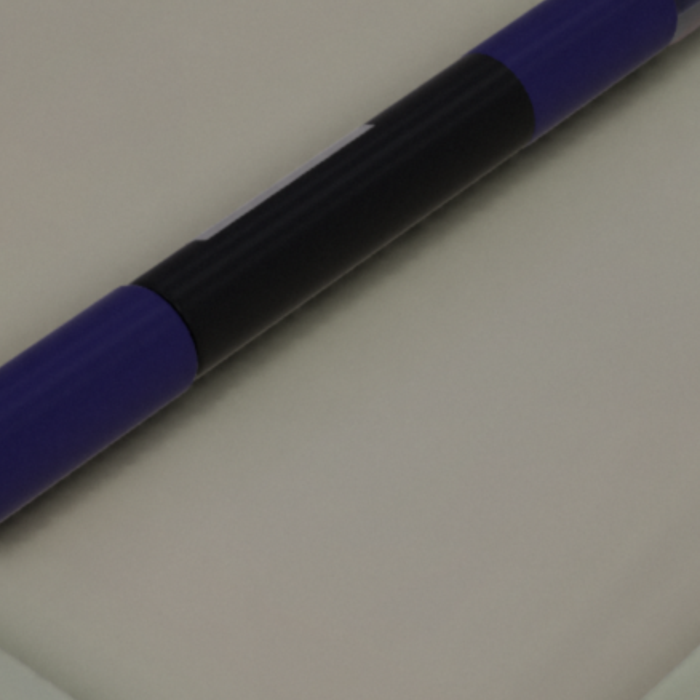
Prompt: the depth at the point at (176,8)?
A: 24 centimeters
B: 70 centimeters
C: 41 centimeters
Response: C: 41 centimeters

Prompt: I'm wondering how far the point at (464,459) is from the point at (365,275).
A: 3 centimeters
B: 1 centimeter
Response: A: 3 centimeters

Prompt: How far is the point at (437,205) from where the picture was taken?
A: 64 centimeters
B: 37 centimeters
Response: B: 37 centimeters

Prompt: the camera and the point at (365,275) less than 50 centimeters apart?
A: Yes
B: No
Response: A: Yes

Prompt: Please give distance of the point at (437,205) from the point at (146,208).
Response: 3 centimeters

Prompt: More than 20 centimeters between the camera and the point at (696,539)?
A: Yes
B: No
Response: A: Yes

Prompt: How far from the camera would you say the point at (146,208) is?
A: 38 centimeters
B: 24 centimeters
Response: A: 38 centimeters

